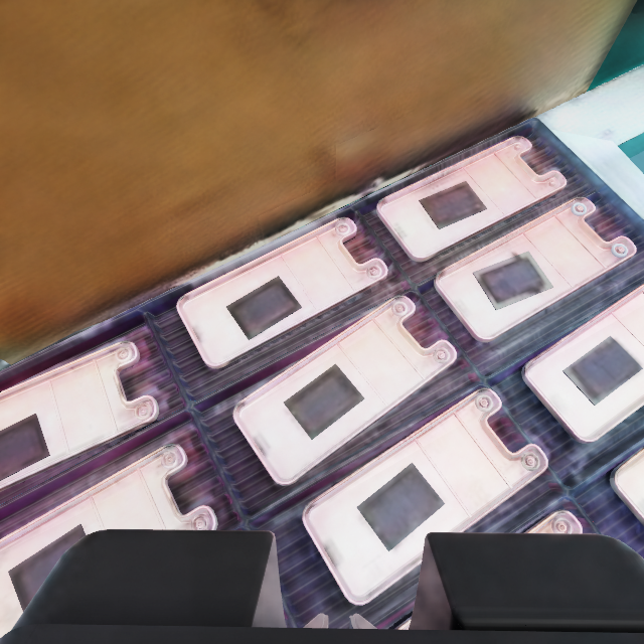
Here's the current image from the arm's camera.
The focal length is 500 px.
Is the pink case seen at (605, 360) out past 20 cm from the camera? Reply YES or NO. YES
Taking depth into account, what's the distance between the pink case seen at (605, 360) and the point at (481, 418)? 6.8 cm
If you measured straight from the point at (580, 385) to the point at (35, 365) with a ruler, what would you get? 25.7 cm
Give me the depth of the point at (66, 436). 22.5 cm
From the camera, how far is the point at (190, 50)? 17.3 cm
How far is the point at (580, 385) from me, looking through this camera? 23.1 cm
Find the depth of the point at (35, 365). 24.0 cm
